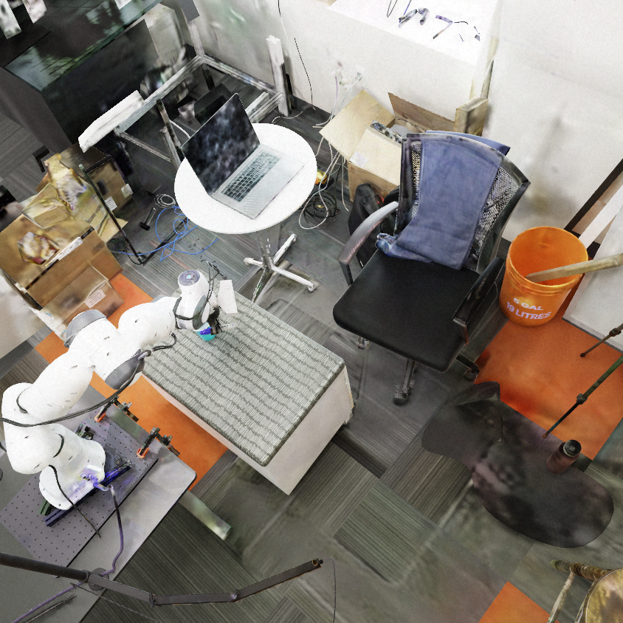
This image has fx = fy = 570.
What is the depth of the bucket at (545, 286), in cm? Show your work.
Real size: about 31.7 cm
Edge pixels: (524, 231), (569, 291)
Apparent size = sqrt((569 - 524)^2 + (291 - 231)^2) = 75 px
Distance from the camera = focal length * real size / apparent size = 570 * 31.7 / 75 = 240.9 cm
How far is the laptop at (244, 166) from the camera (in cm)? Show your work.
Real size: about 38.8 cm
Edge pixels: (203, 124), (275, 197)
Apparent size = sqrt((275 - 203)^2 + (197 - 124)^2) = 103 px
Distance from the camera = focal length * real size / apparent size = 570 * 38.8 / 103 = 214.7 cm
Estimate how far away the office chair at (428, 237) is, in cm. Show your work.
Real size: about 80.1 cm
Edge pixels: (397, 354), (456, 135)
Apparent size = sqrt((456 - 397)^2 + (354 - 135)^2) = 227 px
Distance from the camera = focal length * real size / apparent size = 570 * 80.1 / 227 = 201.1 cm
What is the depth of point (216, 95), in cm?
341.9
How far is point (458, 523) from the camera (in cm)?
229.7
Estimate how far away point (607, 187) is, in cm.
224.7
